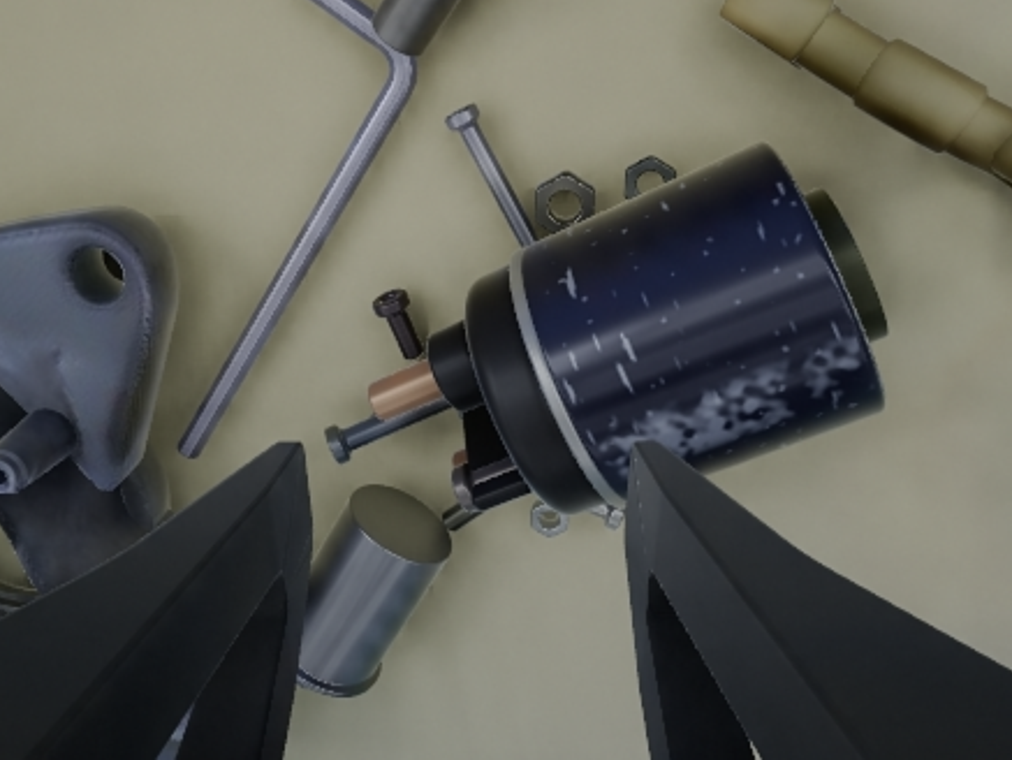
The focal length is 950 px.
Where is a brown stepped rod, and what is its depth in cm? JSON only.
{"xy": [941, 110], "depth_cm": 14.6}
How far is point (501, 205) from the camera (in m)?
0.183
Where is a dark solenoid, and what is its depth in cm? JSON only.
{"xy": [728, 307], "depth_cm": 13.9}
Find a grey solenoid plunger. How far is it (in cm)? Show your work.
Position in the image: (343, 587)
Endpoints: (305, 687), (415, 498)
Apparent span = √((415 − 305)² + (687 − 498)²) = 219 px
Real span ≈ 4.4 cm
Distance = focal length × real span / apparent span = 950 × 4.4 / 219 = 19.1 cm
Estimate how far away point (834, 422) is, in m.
0.149
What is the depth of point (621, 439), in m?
0.147
